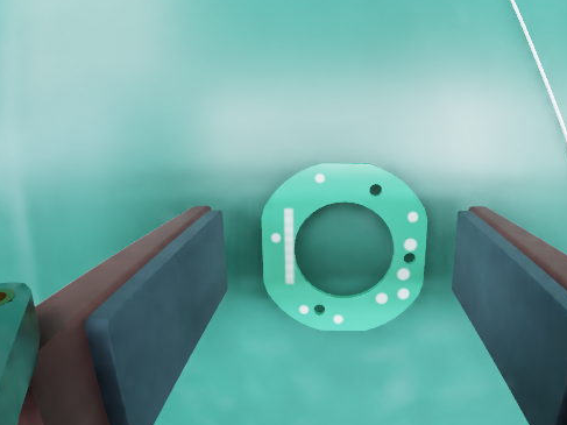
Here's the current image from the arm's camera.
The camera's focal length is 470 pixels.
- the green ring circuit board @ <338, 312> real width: 4 centimetres
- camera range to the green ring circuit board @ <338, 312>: 12 centimetres
